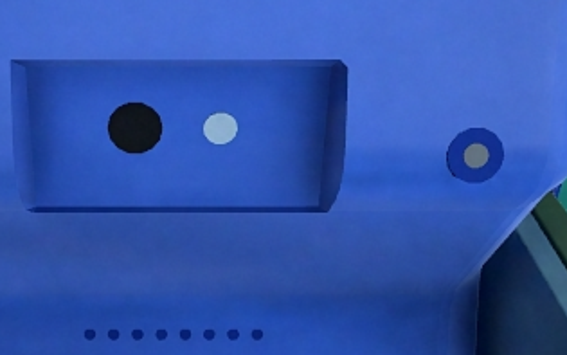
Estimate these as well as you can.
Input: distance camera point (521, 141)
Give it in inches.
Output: 2.9 inches
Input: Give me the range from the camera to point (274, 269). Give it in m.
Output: 0.095 meters
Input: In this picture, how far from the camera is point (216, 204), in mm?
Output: 80 millimeters
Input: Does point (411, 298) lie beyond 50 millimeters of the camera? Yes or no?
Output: yes
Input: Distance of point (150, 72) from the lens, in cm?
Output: 7.3 centimeters
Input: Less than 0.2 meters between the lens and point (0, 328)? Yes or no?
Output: yes
